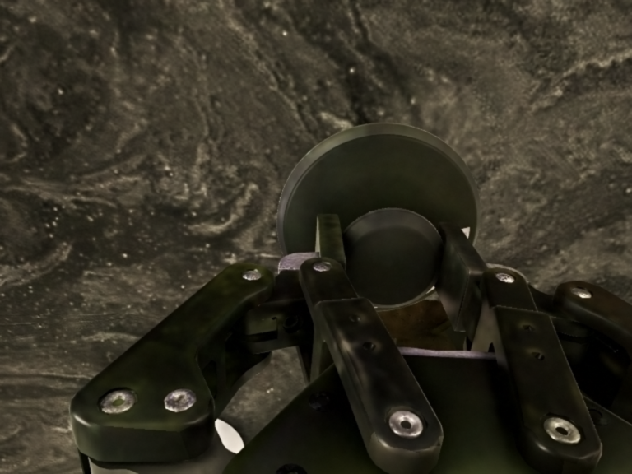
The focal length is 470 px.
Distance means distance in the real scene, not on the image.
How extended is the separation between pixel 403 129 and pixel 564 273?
17.8 cm

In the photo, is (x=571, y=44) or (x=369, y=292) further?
(x=571, y=44)

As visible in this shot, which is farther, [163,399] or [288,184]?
[288,184]

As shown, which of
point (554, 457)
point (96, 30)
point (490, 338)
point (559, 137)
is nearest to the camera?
point (554, 457)

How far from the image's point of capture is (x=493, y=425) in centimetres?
8.3

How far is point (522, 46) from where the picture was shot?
231 mm

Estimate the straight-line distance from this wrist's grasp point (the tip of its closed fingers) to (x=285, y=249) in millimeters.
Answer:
41

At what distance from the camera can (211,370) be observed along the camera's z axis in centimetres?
10.5

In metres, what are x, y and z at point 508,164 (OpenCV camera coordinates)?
(0.105, -0.040, 0.257)

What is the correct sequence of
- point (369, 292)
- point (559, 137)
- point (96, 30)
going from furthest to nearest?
point (559, 137) > point (96, 30) > point (369, 292)

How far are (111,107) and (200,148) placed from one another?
0.05m

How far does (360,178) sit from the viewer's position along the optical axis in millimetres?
170

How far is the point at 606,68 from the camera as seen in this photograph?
0.24 meters

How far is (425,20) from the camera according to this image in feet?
0.74

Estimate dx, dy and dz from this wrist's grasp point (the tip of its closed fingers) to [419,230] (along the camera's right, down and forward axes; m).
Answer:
(0.008, -0.003, -0.020)

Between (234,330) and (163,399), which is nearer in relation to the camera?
(163,399)

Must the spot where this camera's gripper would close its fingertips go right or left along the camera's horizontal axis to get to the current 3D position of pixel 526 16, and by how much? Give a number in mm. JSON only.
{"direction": "right", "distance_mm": 75}

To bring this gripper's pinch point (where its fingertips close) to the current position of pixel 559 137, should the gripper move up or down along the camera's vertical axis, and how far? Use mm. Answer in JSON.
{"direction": "up", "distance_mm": 55}

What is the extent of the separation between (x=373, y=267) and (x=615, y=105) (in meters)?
0.18

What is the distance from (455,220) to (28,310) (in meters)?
0.27

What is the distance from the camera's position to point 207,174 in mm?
258

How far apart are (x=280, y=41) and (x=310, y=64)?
0.71 inches

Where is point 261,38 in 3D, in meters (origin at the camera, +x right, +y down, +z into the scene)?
(-0.026, -0.096, 0.229)

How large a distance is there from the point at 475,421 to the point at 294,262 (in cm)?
6.9

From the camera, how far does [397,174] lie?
0.17m

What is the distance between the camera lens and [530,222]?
0.893ft

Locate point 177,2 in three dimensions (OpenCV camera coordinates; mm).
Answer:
(-65, -110, 222)
